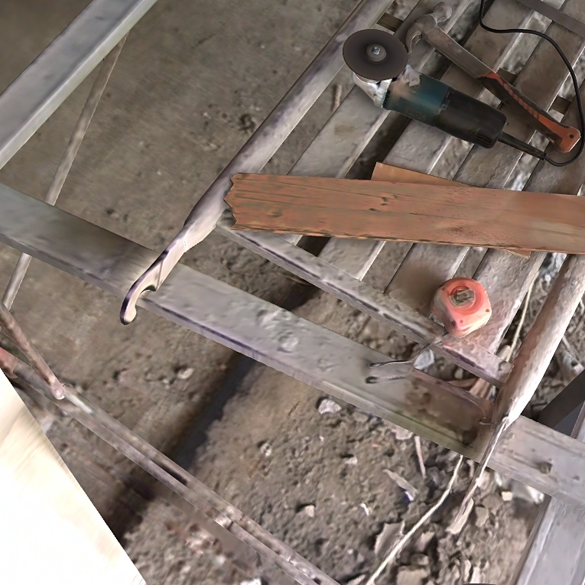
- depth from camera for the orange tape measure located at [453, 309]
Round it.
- Around 110 cm.
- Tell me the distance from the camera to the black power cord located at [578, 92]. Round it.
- Around 131 cm.
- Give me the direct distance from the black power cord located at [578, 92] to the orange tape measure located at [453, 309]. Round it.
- Around 46 cm.
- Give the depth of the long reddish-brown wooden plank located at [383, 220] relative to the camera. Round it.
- Around 117 cm.
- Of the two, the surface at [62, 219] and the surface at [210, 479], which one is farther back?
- The surface at [210, 479].
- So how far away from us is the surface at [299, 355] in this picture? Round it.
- Around 114 cm.
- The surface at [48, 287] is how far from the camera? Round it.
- Around 212 cm.
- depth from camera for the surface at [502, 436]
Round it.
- Around 109 cm.
